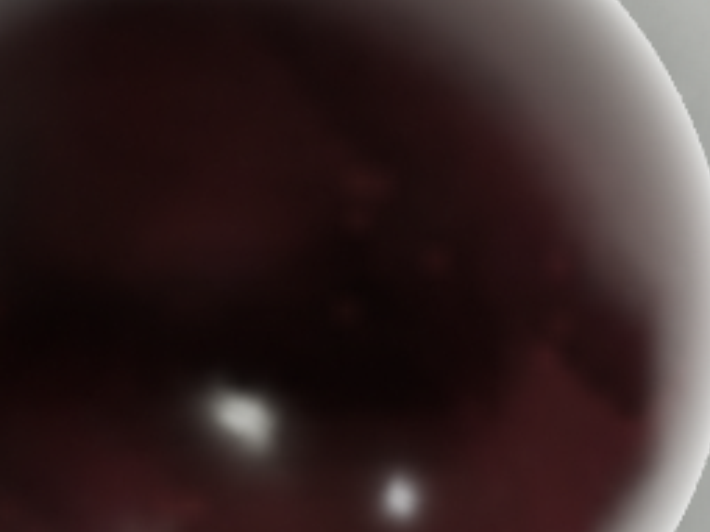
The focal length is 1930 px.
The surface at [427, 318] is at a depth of 86 millimetres.
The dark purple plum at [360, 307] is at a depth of 85 millimetres.
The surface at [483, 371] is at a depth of 87 millimetres.
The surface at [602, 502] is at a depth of 93 millimetres.
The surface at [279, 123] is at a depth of 85 millimetres.
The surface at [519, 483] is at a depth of 89 millimetres.
